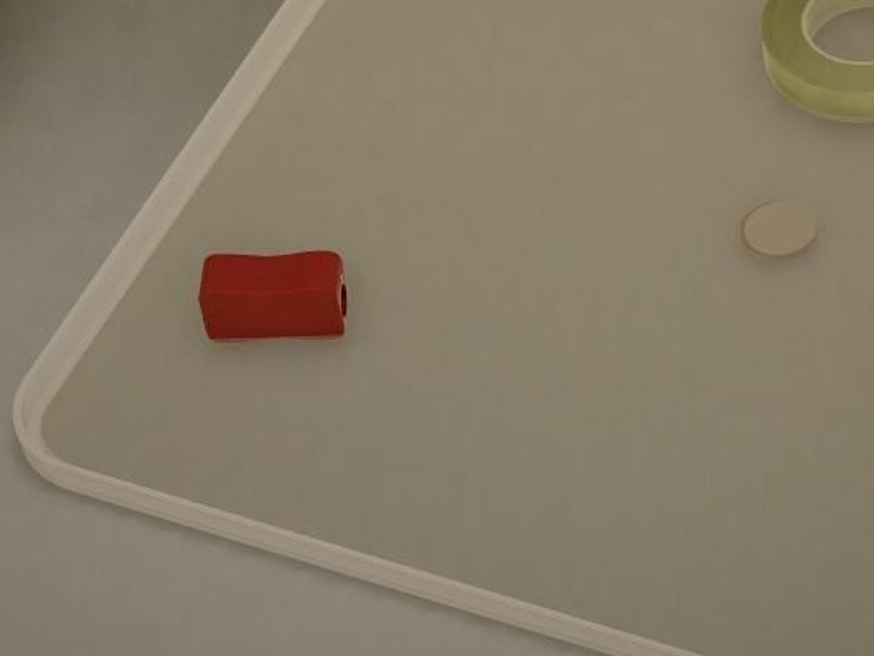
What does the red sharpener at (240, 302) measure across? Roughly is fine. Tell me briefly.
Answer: Just about 2 centimetres.
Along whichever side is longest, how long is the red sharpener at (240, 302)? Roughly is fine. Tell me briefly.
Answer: I'd say 4 centimetres.
